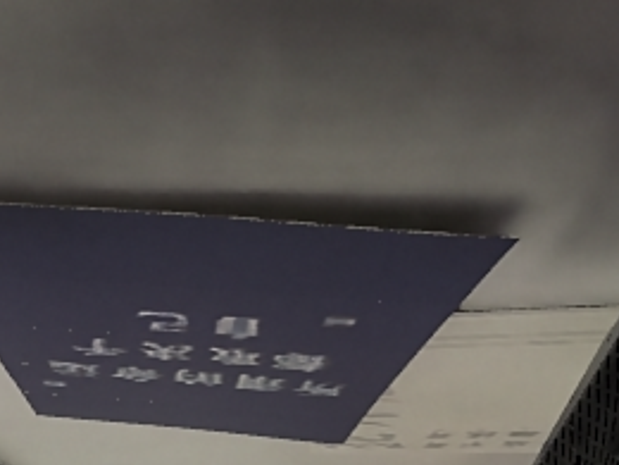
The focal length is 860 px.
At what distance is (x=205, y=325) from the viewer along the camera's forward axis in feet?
0.550

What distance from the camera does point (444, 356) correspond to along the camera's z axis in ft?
0.642

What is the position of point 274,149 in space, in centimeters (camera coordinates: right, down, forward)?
(-0.5, -1.1, 11.6)

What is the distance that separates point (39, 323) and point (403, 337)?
73 mm

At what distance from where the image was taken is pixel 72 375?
203 mm

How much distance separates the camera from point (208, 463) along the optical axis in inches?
12.68

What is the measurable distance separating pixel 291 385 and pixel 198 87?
4.53 inches

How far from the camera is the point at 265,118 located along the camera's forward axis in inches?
4.32

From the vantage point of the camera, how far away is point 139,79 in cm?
10.1

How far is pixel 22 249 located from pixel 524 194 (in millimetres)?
78

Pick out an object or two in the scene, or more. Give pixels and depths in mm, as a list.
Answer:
- postcard (251,361): 188 mm

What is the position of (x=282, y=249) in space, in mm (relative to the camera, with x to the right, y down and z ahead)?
(-5, 3, 134)

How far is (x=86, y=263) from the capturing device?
0.140 metres

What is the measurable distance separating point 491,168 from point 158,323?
75 mm

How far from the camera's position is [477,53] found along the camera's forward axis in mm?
101
